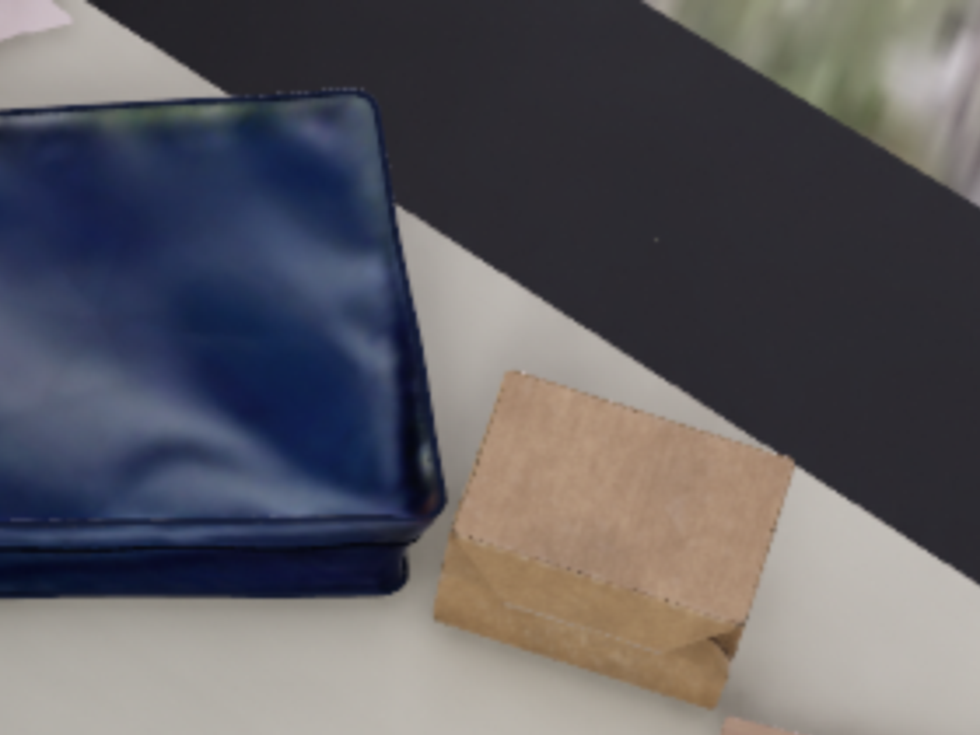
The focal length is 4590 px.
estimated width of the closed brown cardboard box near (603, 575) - 10 cm
